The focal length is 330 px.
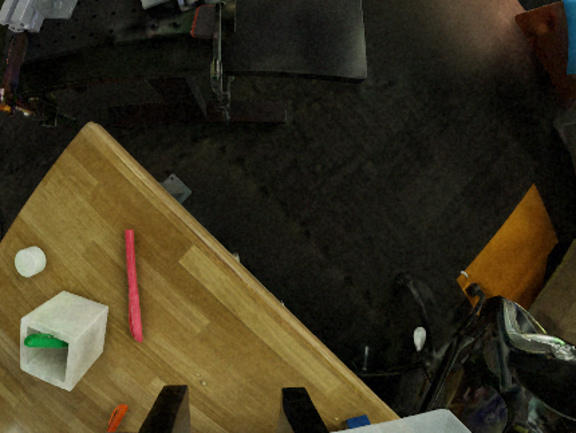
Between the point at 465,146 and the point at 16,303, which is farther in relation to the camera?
the point at 465,146

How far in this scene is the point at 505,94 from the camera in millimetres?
1239

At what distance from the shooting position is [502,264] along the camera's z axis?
1.30m

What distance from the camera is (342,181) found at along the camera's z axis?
1.16m

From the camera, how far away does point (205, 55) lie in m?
0.34

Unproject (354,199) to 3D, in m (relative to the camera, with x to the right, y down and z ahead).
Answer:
(0.234, -0.063, 1.169)

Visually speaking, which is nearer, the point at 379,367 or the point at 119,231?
the point at 119,231

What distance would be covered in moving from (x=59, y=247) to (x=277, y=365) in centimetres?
30.8

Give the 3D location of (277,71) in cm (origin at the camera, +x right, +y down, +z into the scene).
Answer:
(-0.7, -16.1, 35.0)

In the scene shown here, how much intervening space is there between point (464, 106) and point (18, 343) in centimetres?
154.5

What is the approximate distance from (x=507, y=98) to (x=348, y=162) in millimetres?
868

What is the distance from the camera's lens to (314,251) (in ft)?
3.82

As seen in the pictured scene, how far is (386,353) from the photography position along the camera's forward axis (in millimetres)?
1246

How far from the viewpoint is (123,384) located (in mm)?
359

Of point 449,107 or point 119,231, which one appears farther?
point 449,107

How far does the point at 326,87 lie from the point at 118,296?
1.01m

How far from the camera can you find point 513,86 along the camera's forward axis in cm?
124.4
